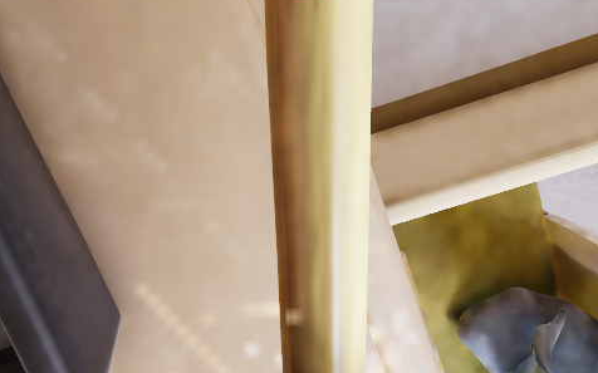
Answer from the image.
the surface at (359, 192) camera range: 6.0 centimeters
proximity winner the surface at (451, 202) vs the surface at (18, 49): the surface at (18, 49)
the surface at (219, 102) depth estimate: 15.0 centimeters
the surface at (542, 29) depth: 28.3 centimeters
